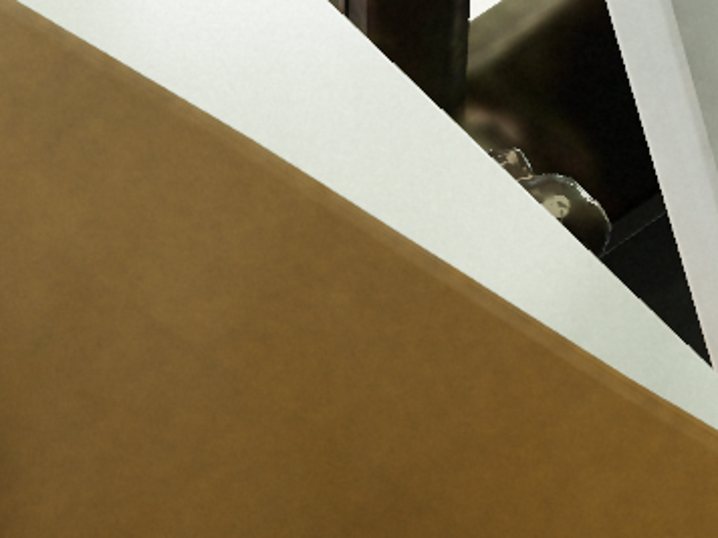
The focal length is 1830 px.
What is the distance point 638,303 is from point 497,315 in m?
0.071

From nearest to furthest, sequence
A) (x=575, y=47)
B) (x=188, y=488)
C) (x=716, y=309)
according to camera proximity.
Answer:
1. (x=188, y=488)
2. (x=716, y=309)
3. (x=575, y=47)

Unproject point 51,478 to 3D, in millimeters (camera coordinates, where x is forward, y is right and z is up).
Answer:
(123, -20, -14)

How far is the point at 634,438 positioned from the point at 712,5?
81 millimetres

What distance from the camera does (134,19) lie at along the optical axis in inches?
8.77

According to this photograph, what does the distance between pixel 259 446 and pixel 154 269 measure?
1.7 centimetres

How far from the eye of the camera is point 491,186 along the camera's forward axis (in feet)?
0.682

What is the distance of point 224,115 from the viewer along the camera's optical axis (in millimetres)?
214

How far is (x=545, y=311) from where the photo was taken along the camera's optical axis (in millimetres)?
198

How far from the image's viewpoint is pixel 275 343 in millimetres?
129

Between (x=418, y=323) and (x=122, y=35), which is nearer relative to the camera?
(x=418, y=323)

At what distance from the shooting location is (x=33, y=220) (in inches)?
5.32

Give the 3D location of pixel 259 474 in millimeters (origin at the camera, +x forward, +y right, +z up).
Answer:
(123, -7, -14)

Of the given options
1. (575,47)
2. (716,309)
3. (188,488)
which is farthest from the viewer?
(575,47)

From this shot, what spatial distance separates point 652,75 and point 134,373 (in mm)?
91

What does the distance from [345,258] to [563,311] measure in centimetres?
6.9

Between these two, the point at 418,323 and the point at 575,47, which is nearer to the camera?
the point at 418,323

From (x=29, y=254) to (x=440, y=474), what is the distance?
34 millimetres

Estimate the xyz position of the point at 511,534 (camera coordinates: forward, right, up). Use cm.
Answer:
(12.1, 1.0, -1.8)

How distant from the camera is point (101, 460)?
0.406 feet

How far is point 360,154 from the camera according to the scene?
0.691 ft

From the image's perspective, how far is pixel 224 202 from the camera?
136mm

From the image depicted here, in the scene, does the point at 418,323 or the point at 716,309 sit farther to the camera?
the point at 716,309
